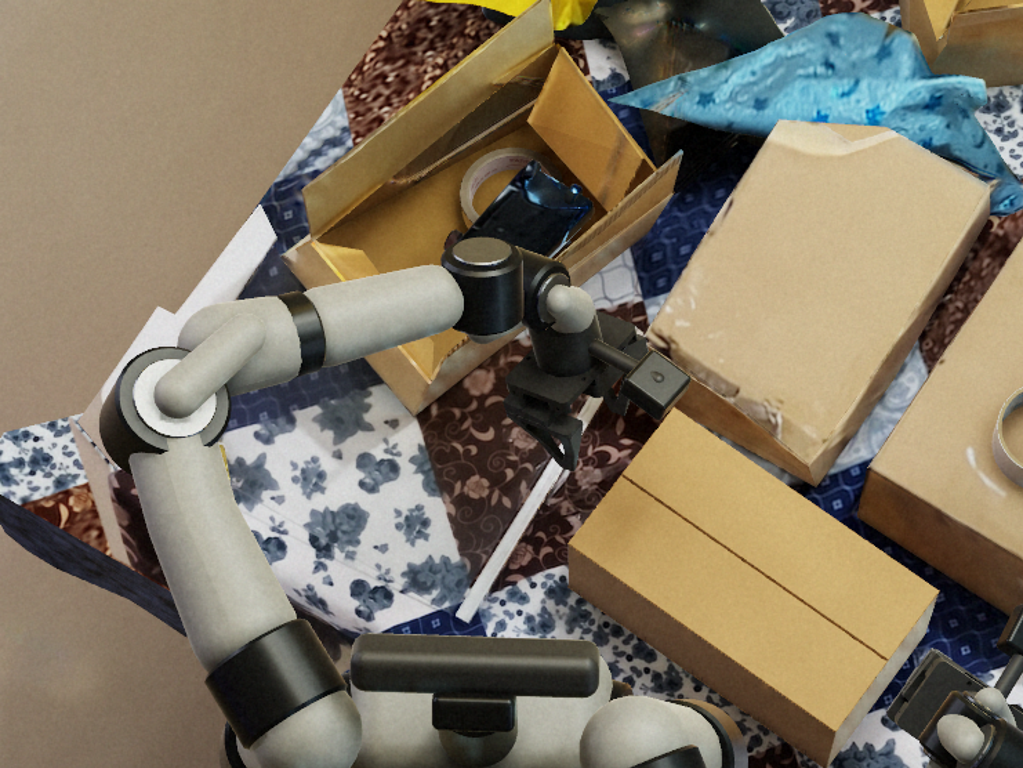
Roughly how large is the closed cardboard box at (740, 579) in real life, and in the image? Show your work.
Real size ≈ 28.9 cm
Edges: (610, 487), (888, 684)
Size in the image = √((888 − 610)² + (684 − 487)²) = 341 px
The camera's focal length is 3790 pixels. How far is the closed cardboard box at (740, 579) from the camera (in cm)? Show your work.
Depth = focal length × real size / size in the image = 3790 × 28.9 / 341 = 321.2 cm
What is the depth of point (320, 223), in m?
3.256
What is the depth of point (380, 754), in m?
2.840
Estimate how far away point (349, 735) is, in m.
2.755
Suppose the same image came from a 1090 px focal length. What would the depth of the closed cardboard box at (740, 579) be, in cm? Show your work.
Depth = focal length × real size / size in the image = 1090 × 28.9 / 341 = 92.4 cm
